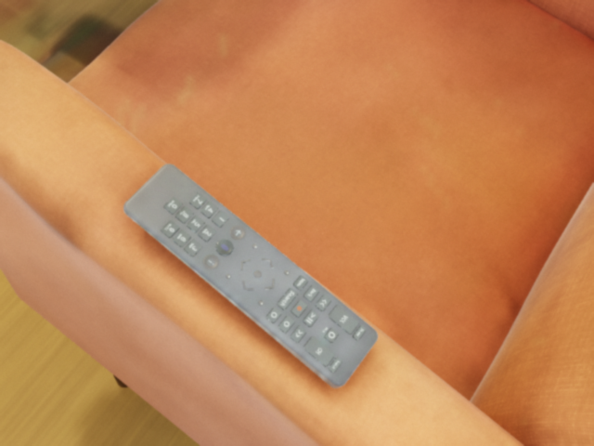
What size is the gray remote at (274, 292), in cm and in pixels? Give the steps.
True size ~ 17.6 cm
Edge pixels: (144, 184), (360, 364)
Size in the image = sqrt((360 - 144)**2 + (364 - 184)**2) = 281 px
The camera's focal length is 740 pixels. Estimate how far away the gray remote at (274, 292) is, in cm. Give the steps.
Depth = focal length * true size / size in the image = 740 * 17.6 / 281 = 46.3 cm
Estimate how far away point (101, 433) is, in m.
1.091
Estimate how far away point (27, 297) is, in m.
0.858
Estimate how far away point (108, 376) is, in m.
1.134
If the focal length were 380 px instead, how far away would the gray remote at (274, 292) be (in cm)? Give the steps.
Depth = focal length * true size / size in the image = 380 * 17.6 / 281 = 23.8 cm
